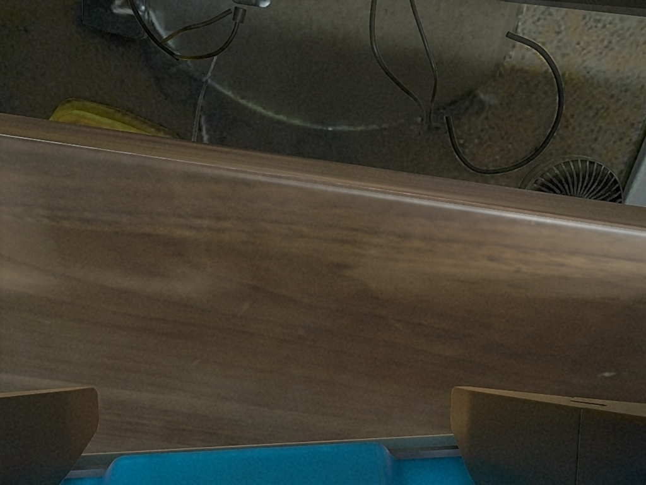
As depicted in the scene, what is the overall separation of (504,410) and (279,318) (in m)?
0.119

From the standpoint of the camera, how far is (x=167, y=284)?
7.64 inches

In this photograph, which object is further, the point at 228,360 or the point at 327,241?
the point at 228,360

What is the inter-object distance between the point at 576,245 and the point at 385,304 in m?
0.072

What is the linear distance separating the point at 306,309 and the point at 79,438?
99 millimetres

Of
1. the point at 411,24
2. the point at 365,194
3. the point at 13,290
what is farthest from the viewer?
the point at 411,24

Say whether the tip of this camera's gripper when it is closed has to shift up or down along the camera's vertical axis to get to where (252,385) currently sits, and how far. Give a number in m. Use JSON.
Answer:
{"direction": "down", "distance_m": 0.023}

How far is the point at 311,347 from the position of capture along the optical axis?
0.205m

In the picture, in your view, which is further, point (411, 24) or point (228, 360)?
point (411, 24)

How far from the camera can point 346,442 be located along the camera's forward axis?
13.8 cm

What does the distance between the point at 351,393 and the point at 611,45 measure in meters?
1.003

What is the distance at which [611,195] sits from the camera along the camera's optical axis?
1023 mm

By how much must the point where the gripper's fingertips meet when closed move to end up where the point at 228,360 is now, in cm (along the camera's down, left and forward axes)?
(1.1, 2.8, 8.8)

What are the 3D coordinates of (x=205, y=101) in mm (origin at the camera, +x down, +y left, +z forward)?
(-287, 239, 1023)

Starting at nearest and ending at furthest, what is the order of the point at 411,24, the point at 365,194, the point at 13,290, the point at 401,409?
1. the point at 365,194
2. the point at 13,290
3. the point at 401,409
4. the point at 411,24

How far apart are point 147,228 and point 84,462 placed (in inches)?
3.21

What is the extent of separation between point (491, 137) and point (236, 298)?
95.2 cm

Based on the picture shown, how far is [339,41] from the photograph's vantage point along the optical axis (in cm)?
96.0

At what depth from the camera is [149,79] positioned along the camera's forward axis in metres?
1.007

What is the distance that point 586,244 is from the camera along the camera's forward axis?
17.9 centimetres

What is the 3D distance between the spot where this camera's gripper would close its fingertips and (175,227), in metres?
0.086

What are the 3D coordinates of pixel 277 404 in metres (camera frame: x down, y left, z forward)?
(0.071, 0.020, 0.221)

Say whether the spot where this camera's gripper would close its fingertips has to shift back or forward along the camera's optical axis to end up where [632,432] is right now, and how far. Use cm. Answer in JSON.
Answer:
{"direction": "back", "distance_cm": 6.2}

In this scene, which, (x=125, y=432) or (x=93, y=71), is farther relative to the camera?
(x=93, y=71)

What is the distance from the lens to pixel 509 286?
189 millimetres

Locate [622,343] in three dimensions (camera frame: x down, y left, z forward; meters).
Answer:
(0.040, -0.119, 0.199)

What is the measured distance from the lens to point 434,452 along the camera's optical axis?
121 millimetres
